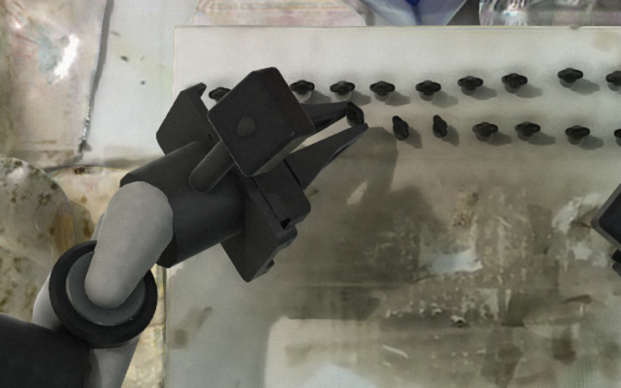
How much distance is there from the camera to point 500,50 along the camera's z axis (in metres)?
1.162

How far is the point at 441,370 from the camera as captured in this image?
113.1 centimetres

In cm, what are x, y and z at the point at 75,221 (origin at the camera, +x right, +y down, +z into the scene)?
(-15.1, 1.8, 124.9)

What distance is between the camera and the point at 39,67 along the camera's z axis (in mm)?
1281

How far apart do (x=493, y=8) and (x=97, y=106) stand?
0.266m

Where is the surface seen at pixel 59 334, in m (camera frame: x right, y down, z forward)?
(-0.129, 0.072, 0.999)

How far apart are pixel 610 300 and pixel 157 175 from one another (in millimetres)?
280

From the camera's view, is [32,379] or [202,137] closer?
[32,379]

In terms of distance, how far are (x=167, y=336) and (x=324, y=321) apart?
0.305 ft

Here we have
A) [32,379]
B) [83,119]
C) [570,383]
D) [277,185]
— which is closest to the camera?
[32,379]

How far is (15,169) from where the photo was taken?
46.72 inches

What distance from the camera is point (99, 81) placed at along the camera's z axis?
1281 millimetres

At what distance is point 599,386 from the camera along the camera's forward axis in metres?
1.124

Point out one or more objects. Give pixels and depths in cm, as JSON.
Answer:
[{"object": "standing black peg", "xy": [526, 130], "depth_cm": 113.2}]

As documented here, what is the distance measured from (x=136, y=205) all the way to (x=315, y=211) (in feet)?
0.519

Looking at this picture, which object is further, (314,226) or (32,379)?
(314,226)

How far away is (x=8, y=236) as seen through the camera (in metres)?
1.185

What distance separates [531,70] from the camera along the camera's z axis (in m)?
1.159
